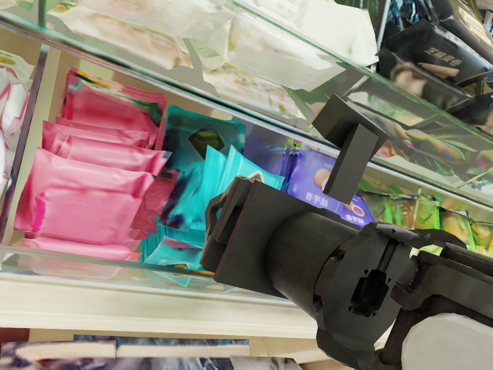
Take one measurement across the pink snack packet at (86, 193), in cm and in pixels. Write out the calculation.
True span: about 6.1 cm
Edge pixels: (75, 240), (93, 164)
Span in the image = sqrt((93 - 75)^2 + (240 - 164)^2) = 78 px
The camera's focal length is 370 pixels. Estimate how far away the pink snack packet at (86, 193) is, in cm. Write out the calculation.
Distance from the camera = focal length * true span / span in the image = 370 * 6.1 / 78 = 28.9 cm
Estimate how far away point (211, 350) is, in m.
0.501
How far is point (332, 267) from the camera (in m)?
0.180
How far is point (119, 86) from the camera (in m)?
0.352
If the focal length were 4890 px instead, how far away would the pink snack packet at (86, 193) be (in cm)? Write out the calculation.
Distance from the camera = focal length * true span / span in the image = 4890 * 6.1 / 78 = 382.4 cm
